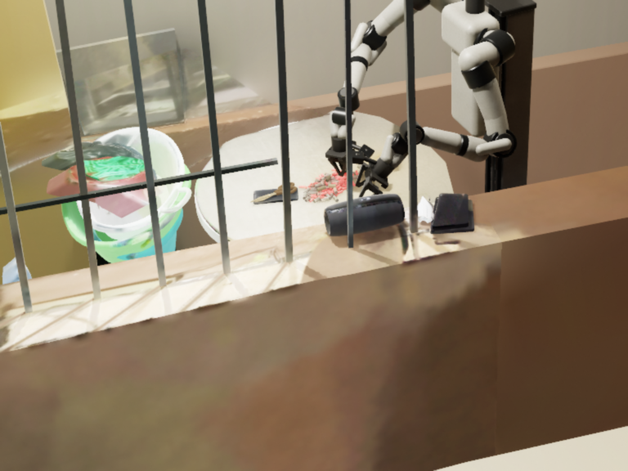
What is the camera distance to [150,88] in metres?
3.893

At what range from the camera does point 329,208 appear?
315.0 centimetres

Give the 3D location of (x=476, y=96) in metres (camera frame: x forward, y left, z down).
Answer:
(3.361, -0.484, -0.416)

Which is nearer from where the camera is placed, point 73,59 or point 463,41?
point 463,41

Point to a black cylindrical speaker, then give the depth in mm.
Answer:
[373, 217], 3141 mm

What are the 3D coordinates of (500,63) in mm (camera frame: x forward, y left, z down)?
(3366, -558, -514)

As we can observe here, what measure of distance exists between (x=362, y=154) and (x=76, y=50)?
1082 mm

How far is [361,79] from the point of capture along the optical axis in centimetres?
359.7

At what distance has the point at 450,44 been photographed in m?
3.538

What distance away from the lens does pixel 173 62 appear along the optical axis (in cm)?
385.6

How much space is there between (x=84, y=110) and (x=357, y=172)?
38.51 inches

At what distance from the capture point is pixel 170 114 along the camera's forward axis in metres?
3.961

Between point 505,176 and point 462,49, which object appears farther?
point 505,176

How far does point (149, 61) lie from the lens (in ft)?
12.582

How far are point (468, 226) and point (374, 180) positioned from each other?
341 millimetres

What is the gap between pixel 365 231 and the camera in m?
3.171

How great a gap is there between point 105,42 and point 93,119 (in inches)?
11.35

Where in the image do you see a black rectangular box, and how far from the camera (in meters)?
(453, 215), 3.193 meters
